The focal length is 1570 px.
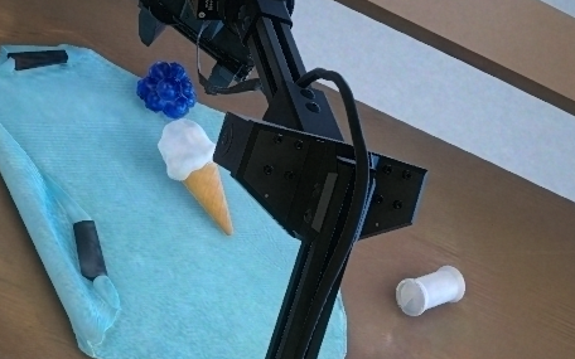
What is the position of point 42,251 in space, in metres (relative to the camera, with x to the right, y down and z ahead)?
(-0.164, 0.048, 1.051)

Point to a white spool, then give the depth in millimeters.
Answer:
(409, 301), 1199 millimeters

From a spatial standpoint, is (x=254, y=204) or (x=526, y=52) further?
(x=526, y=52)

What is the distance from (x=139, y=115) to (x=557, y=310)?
0.383 meters

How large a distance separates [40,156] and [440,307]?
0.335m

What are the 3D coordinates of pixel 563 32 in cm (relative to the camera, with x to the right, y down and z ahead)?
(23.7, -12.7, 135.2)

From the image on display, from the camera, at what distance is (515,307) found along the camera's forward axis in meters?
1.272

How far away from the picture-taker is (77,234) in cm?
107.6

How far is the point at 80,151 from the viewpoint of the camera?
3.762 ft

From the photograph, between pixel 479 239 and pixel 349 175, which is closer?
pixel 349 175

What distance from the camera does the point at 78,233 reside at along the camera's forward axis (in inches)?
42.37

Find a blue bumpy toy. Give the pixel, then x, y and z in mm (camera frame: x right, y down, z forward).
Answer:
[156,87], at (-100, -71, 1204)

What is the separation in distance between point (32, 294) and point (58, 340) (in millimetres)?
39

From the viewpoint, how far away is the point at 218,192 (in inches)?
45.51

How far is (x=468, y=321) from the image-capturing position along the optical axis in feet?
4.040

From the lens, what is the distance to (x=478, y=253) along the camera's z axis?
129.9 centimetres

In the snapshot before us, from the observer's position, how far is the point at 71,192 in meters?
1.113

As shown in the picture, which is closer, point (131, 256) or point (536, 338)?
point (131, 256)

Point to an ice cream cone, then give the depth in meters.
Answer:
(198, 173), 1.151 meters

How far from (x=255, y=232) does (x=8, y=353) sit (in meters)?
0.252
